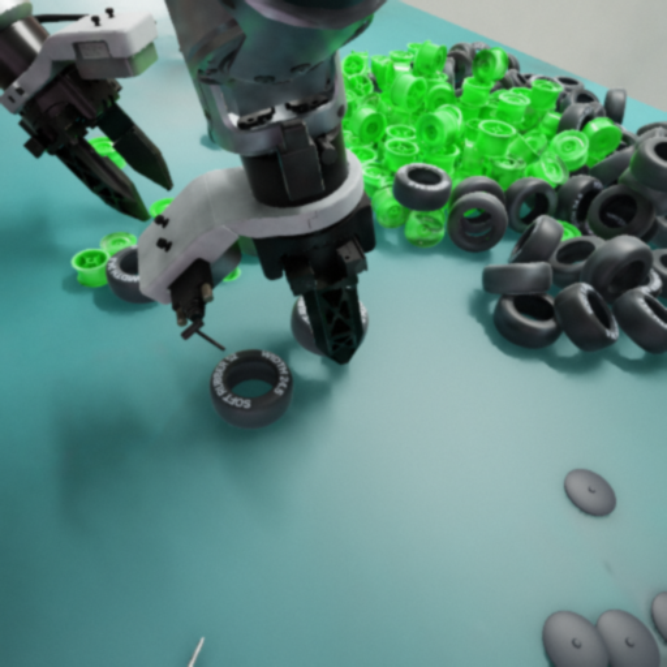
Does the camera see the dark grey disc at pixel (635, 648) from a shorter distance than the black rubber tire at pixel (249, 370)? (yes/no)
Yes
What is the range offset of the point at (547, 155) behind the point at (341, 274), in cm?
20.8 centimeters
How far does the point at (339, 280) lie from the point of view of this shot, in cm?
24.5 centimeters
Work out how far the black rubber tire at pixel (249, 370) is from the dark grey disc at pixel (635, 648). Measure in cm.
24.4 centimeters
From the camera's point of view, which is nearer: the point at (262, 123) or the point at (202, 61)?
The point at (202, 61)
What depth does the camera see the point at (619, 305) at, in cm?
35.5 centimeters
